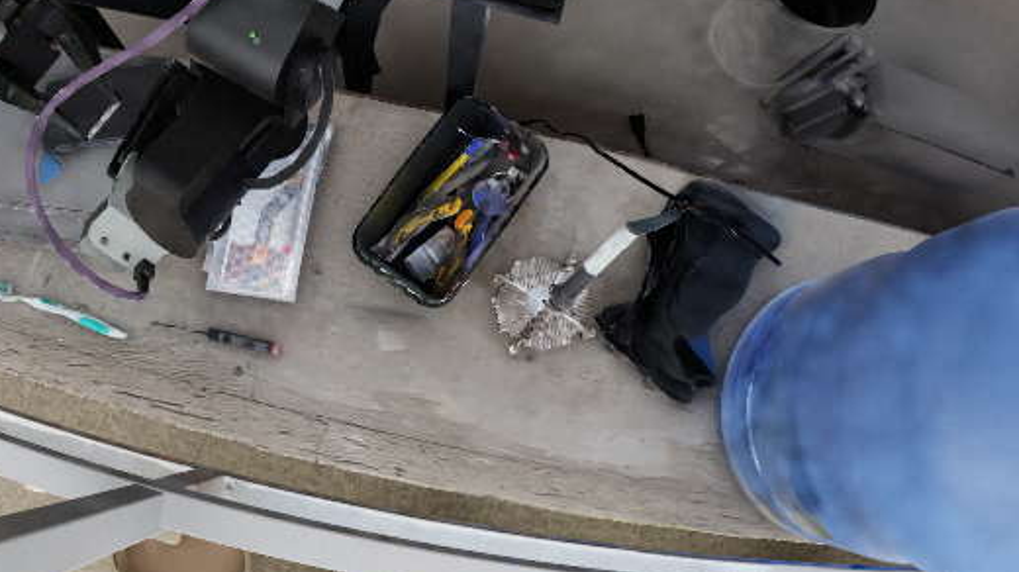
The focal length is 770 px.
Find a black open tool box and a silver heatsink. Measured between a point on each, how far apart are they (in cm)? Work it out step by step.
Black open tool box: pixel (469, 118), depth ≈ 77.5 cm
Silver heatsink: pixel (516, 306), depth ≈ 72.7 cm
Gap in the image plane ≈ 19.5 cm
Depth gap = 77.5 - 72.7 = 4.8 cm
Distance = √(gap in the image plane² + depth gap²) = √(19.5² + 4.8²) = 20.1 cm
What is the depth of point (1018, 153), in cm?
118.8
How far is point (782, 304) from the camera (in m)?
0.746
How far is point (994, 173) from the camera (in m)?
1.273
